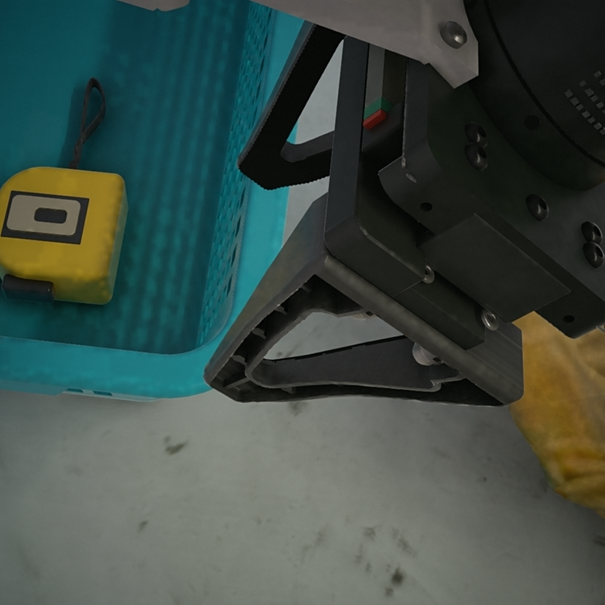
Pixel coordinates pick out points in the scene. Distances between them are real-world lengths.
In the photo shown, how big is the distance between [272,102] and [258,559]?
0.756 ft

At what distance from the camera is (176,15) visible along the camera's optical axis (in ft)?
2.056

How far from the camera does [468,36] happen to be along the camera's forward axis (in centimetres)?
24.9

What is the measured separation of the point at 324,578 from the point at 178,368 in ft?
0.412

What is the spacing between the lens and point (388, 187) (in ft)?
0.773

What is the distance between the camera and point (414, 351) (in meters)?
0.270

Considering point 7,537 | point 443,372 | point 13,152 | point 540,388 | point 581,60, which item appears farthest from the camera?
point 13,152

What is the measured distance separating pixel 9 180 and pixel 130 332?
0.284 ft

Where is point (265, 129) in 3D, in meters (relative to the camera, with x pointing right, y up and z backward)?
(-0.010, 0.048, -0.341)

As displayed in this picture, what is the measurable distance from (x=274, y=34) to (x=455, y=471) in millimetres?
199

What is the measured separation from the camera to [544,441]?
1.407 ft

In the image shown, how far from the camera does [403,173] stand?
0.764ft

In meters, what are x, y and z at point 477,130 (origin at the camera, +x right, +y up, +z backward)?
(0.035, 0.034, -0.242)

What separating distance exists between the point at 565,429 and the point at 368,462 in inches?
4.63

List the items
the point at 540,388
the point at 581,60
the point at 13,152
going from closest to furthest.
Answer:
1. the point at 581,60
2. the point at 540,388
3. the point at 13,152

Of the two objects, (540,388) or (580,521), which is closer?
(540,388)

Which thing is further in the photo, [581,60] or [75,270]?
[75,270]

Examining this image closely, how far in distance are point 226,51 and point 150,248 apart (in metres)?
0.120

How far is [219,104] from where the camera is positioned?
23.69 inches

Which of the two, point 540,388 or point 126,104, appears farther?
point 126,104

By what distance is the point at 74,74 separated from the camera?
60.6cm

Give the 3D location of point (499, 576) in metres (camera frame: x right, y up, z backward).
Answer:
(0.081, -0.113, -0.502)

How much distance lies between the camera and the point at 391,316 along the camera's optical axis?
0.824 feet
